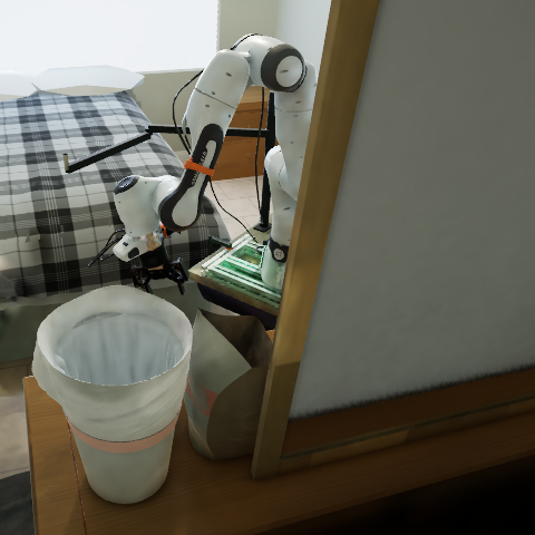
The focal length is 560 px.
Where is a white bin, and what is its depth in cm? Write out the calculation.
Pixel: (152, 465)
Endpoints: (84, 468), (169, 464)
Span in pixels = √((169 - 84)² + (468 - 464)²) = 85 px
True span ≈ 14.7 cm
Depth = focal length · true span / span in pixels = 560 · 14.7 / 85 = 96.8 cm
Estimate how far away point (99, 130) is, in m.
3.051
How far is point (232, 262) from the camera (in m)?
1.809
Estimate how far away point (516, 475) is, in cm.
116.9
